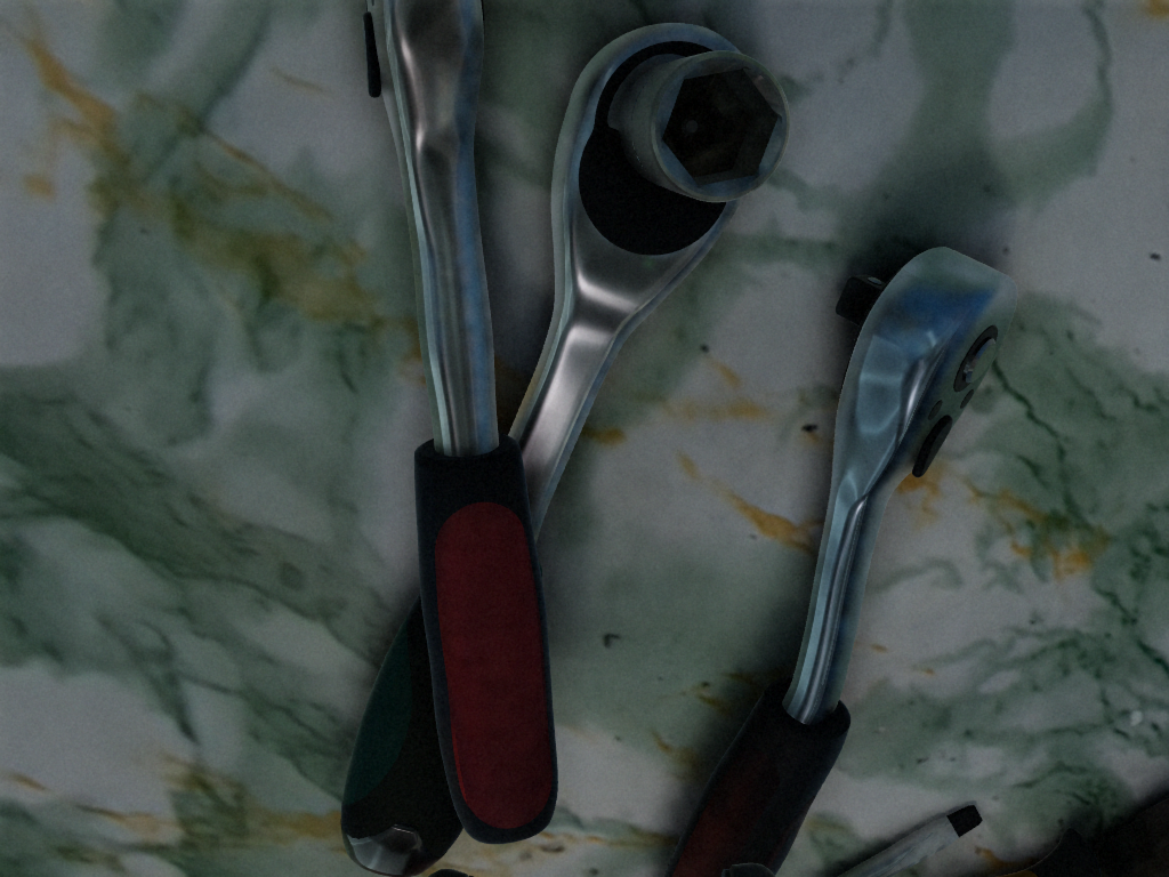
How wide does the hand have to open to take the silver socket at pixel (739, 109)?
Approximately 1.6cm.
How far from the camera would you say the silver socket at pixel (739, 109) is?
Approximately 13.5cm.
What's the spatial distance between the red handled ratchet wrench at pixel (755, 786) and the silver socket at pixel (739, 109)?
Approximately 11.6cm.
